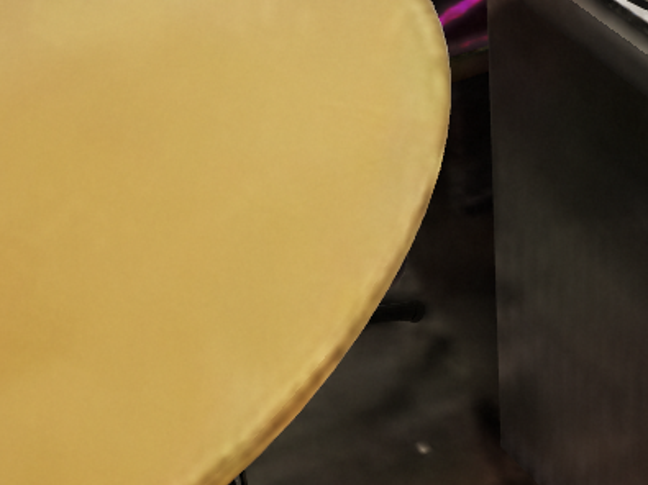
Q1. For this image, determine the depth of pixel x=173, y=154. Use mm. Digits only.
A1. 504

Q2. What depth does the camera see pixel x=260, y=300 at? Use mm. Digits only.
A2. 467

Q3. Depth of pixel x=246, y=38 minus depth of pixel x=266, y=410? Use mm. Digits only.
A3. 86

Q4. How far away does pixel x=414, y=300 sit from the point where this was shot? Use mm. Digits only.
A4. 1697

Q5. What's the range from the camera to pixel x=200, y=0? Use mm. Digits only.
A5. 547

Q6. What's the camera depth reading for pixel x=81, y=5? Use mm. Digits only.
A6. 560

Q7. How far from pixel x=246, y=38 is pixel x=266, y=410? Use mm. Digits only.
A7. 128

